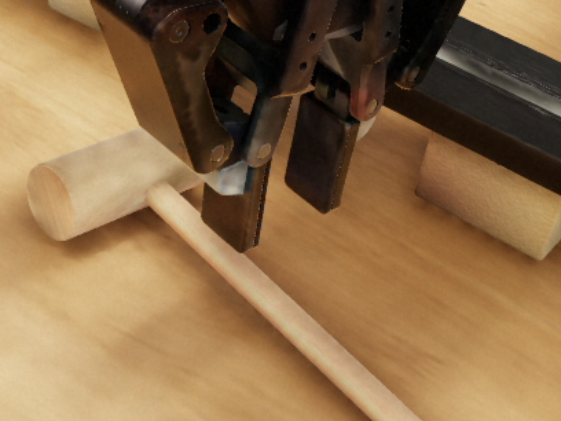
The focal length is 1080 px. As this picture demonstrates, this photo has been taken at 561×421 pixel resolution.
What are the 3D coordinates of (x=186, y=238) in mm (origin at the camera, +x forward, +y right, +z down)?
(379, -33, 10)

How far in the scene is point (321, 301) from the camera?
38.3cm

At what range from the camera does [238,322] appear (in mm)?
369

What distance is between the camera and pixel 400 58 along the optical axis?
349mm

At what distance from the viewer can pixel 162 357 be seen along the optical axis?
35.2cm

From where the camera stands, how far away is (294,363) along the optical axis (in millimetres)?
358

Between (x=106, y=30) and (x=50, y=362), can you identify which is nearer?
(x=106, y=30)

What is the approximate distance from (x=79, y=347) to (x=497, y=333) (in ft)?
0.478

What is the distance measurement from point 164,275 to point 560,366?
0.142 metres

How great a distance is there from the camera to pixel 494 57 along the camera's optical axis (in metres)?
0.426

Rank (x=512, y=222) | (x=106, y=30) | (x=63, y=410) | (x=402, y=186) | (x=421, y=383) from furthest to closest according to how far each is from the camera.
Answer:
(x=402, y=186), (x=512, y=222), (x=421, y=383), (x=63, y=410), (x=106, y=30)

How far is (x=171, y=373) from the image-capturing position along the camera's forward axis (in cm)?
34.7

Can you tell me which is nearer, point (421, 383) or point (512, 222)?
point (421, 383)

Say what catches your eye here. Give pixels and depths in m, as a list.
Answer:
- wooden mallet [59, 207]: 0.374 m
- long black slab [517, 142]: 0.381 m

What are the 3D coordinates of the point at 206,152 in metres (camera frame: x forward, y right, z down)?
(0.297, -0.020, -0.016)

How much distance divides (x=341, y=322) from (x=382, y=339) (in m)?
0.015

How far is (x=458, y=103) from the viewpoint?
1.291 ft

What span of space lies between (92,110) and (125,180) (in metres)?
0.086
